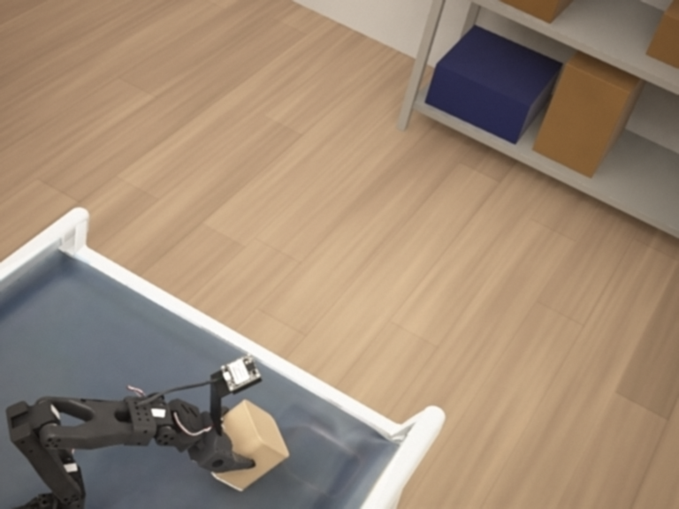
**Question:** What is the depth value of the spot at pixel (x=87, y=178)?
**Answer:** Around 2.96 meters

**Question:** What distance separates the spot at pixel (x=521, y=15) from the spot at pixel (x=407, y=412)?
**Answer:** Around 1.21 meters

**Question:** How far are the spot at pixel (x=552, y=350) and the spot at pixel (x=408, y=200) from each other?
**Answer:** Around 0.65 meters

